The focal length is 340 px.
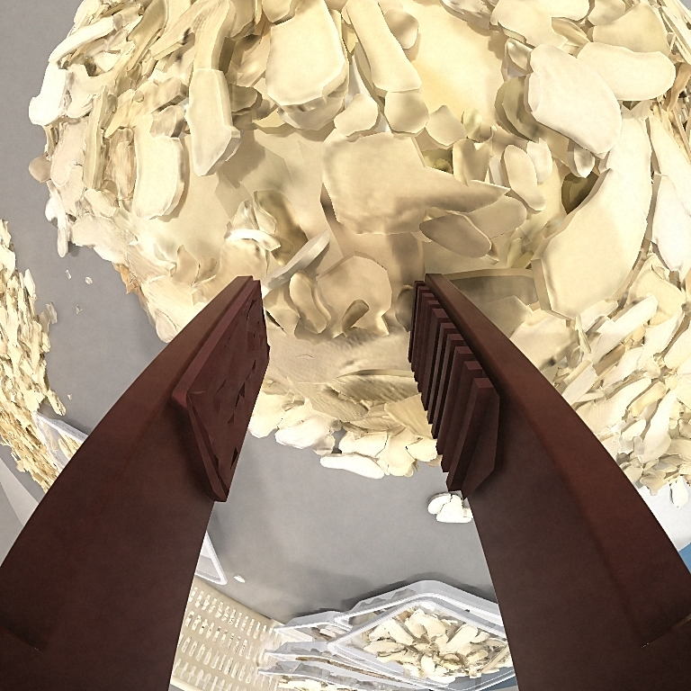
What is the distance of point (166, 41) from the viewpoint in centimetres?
6.8

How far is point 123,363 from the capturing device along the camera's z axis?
237 millimetres

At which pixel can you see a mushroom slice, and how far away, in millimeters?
(343, 282), 81 millimeters

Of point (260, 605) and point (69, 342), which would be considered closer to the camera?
point (69, 342)

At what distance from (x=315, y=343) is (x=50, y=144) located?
22.5 centimetres

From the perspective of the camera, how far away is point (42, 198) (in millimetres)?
189

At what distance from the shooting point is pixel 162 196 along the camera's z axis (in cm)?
8.4

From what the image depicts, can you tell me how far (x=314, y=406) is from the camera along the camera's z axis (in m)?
0.154

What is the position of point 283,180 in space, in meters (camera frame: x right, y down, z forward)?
(-0.016, -0.043, 0.081)

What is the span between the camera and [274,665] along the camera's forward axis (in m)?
0.326

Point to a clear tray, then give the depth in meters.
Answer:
(59, 461), 0.332 meters

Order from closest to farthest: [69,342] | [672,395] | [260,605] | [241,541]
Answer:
[672,395] < [69,342] < [241,541] < [260,605]

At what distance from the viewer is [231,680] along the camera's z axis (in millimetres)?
297

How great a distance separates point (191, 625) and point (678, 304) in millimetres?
621

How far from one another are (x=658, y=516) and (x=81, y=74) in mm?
549

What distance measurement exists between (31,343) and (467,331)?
423 mm

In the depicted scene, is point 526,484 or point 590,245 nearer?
point 526,484

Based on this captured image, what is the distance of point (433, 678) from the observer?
271 millimetres

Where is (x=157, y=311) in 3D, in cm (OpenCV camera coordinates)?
(-8.2, -1.5, 13.2)
